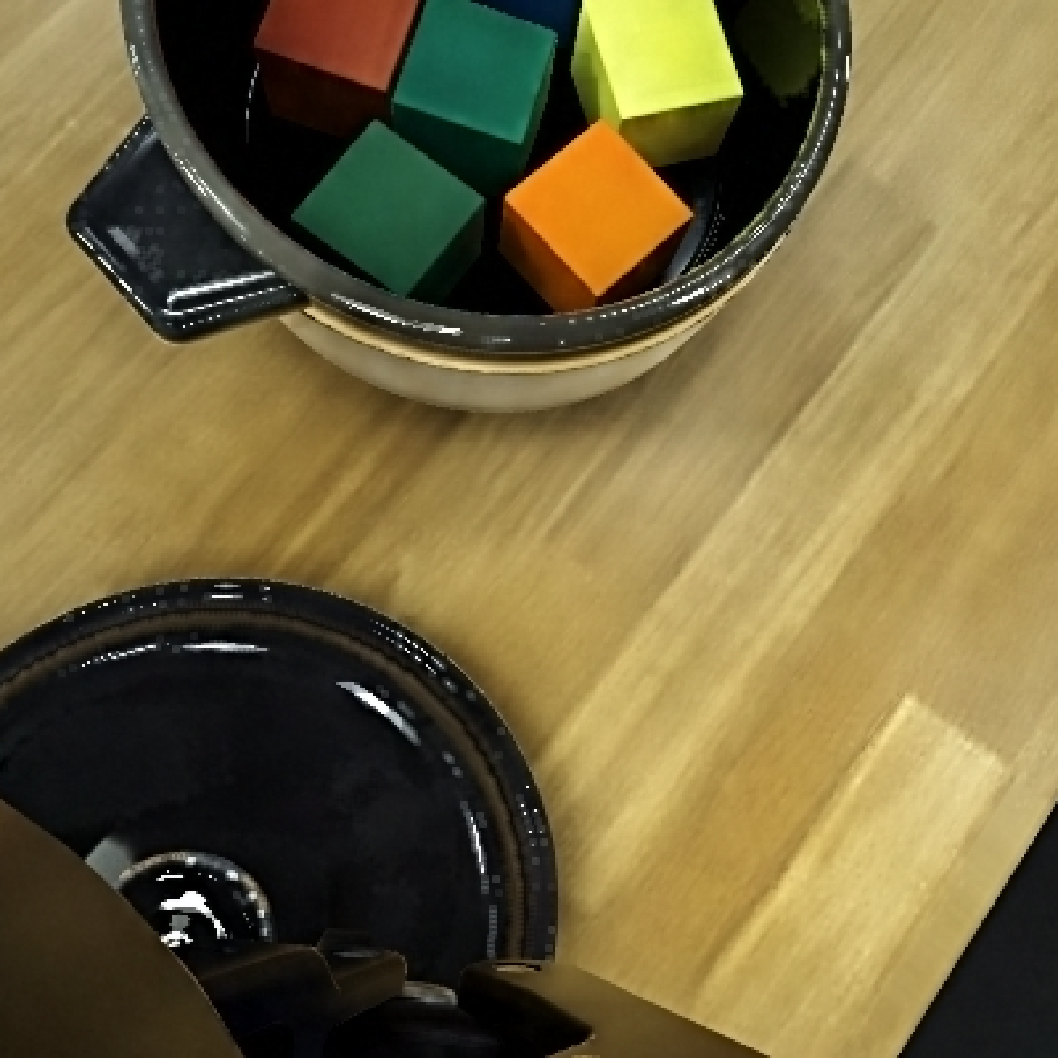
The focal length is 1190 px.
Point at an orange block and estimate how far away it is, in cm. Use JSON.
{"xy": [567, 247], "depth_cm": 22.3}
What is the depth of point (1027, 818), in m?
0.254
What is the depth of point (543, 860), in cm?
22.5
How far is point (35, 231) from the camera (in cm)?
23.6
